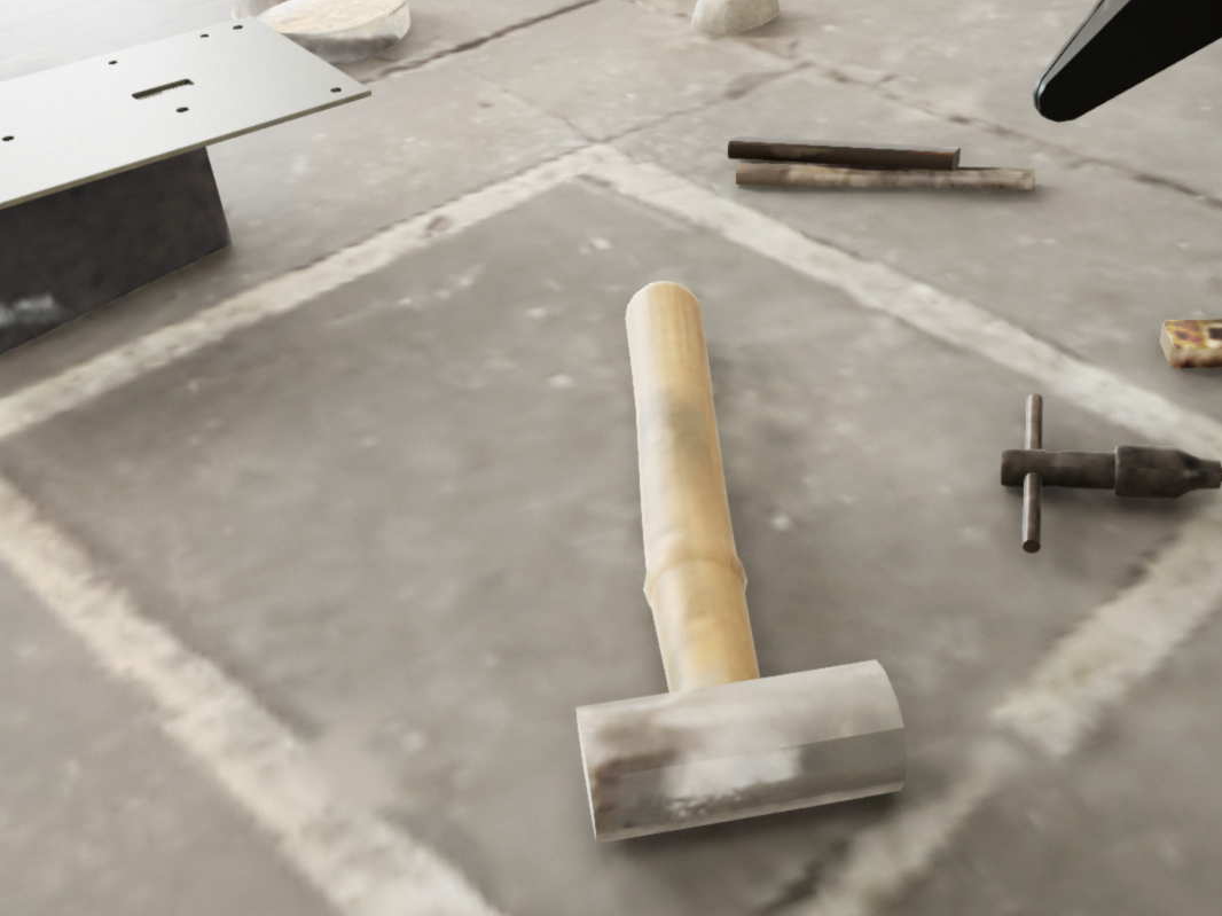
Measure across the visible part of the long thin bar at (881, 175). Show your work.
Real size ≈ 12.9 cm
Edge pixels: (736, 174), (1035, 178)
Apparent size = √((1035 − 736)² + (178 − 174)²) = 299 px
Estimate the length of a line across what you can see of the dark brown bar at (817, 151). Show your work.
Real size ≈ 10.2 cm
Edge pixels: (728, 146), (959, 159)
Apparent size = √((959 − 728)² + (159 − 146)²) = 231 px
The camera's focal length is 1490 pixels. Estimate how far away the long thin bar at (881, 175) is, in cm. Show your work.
Depth = focal length × real size ÷ apparent size = 1490 × 12.9 ÷ 299 = 64.3 cm
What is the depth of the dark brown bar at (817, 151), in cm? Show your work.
Depth = focal length × real size ÷ apparent size = 1490 × 10.2 ÷ 231 = 65.8 cm
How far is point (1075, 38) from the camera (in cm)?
19.5
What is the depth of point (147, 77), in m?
0.603
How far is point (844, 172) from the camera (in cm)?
64.6
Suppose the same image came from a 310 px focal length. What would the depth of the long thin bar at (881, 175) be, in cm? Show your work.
Depth = focal length × real size ÷ apparent size = 310 × 12.9 ÷ 299 = 13.4 cm
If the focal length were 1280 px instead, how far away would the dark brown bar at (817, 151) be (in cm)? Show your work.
Depth = focal length × real size ÷ apparent size = 1280 × 10.2 ÷ 231 = 56.5 cm
